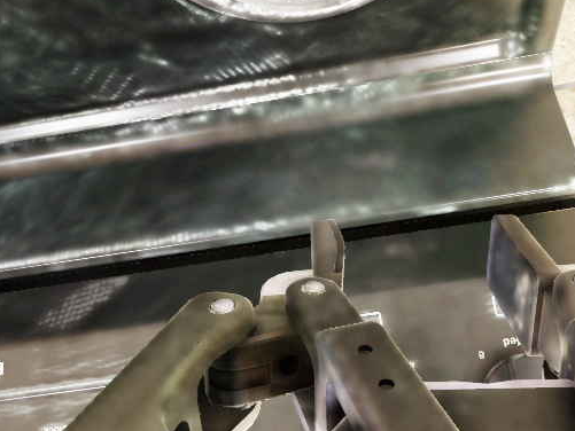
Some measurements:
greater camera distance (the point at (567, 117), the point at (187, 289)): The point at (567, 117).
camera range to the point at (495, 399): 95 mm.
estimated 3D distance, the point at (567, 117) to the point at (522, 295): 402 mm.
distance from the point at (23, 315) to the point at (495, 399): 328 mm.
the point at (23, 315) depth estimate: 362 mm.
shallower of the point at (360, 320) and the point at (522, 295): The point at (360, 320).
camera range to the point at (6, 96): 397 mm.
